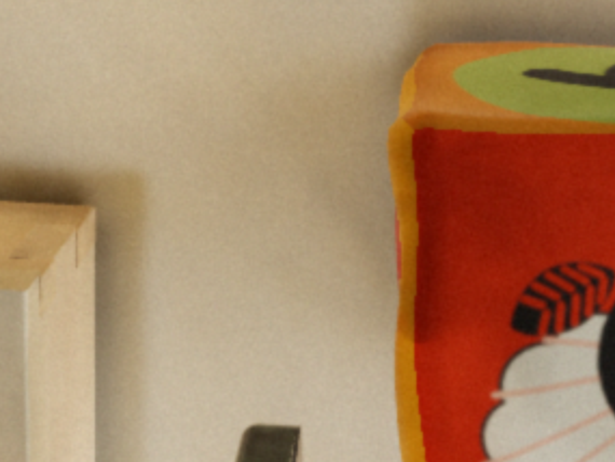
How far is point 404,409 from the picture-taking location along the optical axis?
21.5cm

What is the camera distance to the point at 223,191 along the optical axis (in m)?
0.286

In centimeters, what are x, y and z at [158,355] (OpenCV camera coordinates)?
(-3.4, 2.8, 29.9)

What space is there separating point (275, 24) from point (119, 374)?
0.089m

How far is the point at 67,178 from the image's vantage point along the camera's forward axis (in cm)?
28.7

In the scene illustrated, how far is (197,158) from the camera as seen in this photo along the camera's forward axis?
0.284 m

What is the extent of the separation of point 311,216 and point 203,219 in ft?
0.079

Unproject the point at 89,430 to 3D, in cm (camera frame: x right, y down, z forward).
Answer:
(-4.9, 4.5, 29.8)

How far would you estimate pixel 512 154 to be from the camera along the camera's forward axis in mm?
194

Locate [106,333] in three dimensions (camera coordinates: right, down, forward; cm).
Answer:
(-4.5, 2.3, 29.8)

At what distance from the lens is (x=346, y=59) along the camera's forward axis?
27.5 cm

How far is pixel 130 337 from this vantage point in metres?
0.298

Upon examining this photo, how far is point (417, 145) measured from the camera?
0.651 ft

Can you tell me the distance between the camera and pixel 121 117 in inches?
11.11
